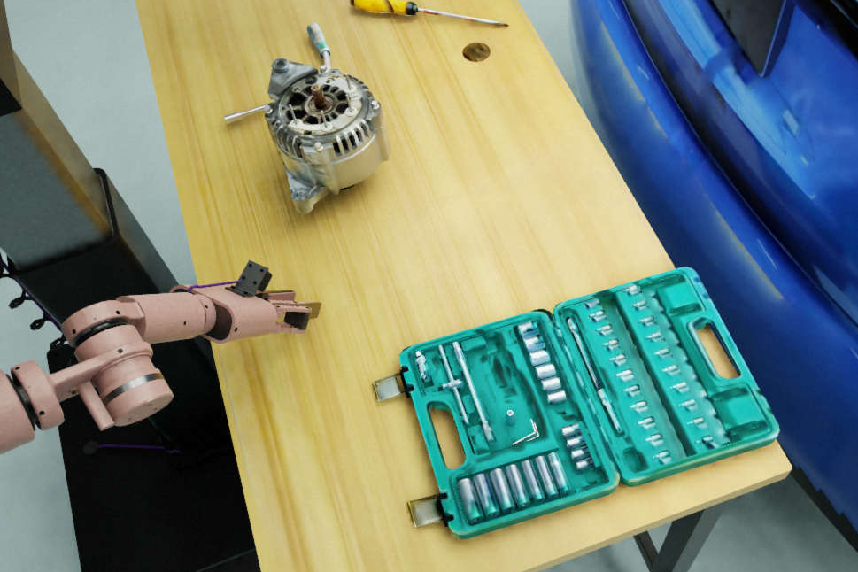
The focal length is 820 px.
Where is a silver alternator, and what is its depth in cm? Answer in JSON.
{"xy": [328, 108], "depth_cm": 107.3}
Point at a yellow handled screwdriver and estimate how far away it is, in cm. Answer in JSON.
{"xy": [408, 10], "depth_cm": 132.7}
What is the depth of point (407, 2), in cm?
132.7
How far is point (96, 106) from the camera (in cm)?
246.1
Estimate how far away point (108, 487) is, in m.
1.507
